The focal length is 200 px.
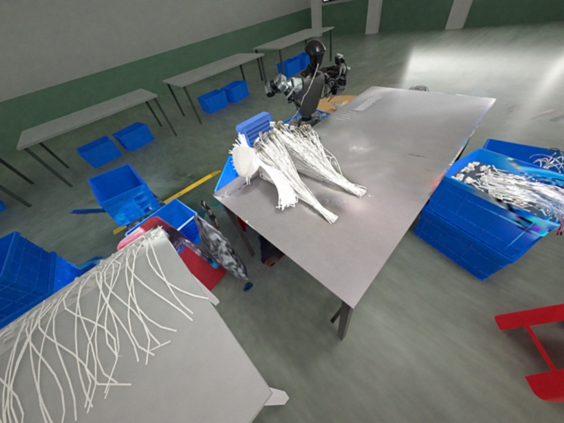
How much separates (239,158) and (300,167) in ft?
1.253

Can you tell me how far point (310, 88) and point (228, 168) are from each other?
92.5 centimetres

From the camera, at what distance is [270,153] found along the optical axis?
118.7 cm

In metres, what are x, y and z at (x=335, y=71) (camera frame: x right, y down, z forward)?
(0.319, -0.840, 1.205)

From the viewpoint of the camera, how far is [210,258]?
5.098ft

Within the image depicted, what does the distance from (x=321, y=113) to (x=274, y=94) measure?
5.201ft

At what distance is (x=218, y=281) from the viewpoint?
166.6cm

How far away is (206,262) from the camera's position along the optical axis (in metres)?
1.513

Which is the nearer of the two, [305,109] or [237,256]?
[237,256]

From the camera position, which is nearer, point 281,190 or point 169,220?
point 281,190

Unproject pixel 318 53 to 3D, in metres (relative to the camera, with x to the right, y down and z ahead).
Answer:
(0.235, -1.028, 1.310)

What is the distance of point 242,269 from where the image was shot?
1.504 m

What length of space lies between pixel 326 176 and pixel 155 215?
1.680 meters

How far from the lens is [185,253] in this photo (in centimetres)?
135.9

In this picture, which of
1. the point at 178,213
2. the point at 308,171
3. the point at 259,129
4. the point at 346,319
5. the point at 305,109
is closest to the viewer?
the point at 346,319

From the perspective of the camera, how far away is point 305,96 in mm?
1504

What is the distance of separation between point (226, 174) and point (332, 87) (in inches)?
41.93

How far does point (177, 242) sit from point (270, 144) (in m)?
0.859

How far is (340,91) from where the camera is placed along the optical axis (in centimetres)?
143.8

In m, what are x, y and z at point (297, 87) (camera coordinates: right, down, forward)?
(0.098, -0.775, 1.255)

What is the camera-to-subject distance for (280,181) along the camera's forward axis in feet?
3.472

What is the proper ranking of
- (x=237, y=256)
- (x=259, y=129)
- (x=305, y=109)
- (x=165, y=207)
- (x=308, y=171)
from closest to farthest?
(x=308, y=171) → (x=237, y=256) → (x=305, y=109) → (x=165, y=207) → (x=259, y=129)

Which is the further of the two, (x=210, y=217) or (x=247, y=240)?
(x=247, y=240)
